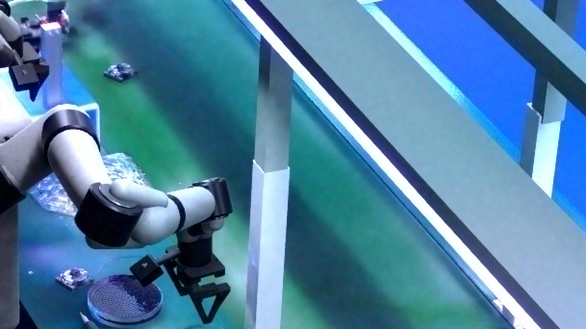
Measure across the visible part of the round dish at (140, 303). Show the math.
Physical size ~ 12.9 cm
Edge pixels: (87, 301), (162, 301)
Size in pixels = 162 - 87 = 75 px
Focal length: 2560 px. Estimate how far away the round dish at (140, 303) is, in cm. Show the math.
Distance = focal length * physical size / size in pixels = 2560 * 12.9 / 75 = 440.3 cm
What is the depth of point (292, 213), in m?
4.694
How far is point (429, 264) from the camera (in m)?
4.566
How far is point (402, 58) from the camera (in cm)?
320.2
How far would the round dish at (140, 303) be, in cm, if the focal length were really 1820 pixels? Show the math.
Distance = focal length * physical size / size in pixels = 1820 * 12.9 / 75 = 313.0 cm
